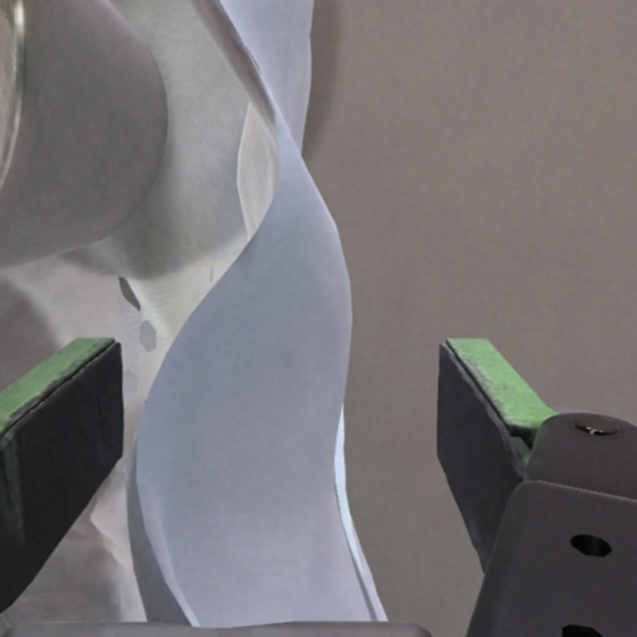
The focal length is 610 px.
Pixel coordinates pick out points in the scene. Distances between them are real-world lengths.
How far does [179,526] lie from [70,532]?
1.571 feet

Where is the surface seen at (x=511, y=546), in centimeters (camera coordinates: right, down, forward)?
(1.2, 1.5, 3.9)

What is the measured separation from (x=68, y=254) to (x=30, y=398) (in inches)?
17.82

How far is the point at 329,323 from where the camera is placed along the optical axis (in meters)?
0.114

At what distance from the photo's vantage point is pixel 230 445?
9.2cm

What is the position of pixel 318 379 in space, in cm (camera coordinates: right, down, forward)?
(0.0, 1.2, 11.7)

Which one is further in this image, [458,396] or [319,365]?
[319,365]

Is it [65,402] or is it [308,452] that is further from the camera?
[308,452]

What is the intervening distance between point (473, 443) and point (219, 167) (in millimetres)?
392

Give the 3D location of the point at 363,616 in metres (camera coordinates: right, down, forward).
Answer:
(0.012, 0.082, 0.166)

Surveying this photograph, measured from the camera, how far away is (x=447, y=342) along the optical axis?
0.107 meters

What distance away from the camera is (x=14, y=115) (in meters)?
0.266

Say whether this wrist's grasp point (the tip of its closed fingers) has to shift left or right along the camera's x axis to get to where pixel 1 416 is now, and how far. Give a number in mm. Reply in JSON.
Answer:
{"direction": "left", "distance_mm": 32}

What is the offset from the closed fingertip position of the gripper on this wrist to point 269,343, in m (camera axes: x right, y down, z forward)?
(-0.001, -0.010, -0.023)

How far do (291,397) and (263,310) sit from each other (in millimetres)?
26

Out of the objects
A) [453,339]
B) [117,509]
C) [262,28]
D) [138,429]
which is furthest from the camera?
[117,509]

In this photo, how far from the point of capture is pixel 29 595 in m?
0.508

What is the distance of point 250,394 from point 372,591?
11.4 cm

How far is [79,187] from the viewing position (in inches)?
14.12

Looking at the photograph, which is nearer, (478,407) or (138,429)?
(138,429)

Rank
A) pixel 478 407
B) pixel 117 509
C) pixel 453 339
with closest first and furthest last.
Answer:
1. pixel 478 407
2. pixel 453 339
3. pixel 117 509

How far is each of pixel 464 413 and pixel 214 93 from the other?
0.405 meters

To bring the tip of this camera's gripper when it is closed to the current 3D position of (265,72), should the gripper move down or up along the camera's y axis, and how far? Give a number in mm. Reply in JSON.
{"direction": "up", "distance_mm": 72}

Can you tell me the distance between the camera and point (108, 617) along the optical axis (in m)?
0.480

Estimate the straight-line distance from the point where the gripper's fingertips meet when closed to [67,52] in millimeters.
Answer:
278

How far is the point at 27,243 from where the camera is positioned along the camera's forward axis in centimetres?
35.6

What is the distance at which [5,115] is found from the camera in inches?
10.51
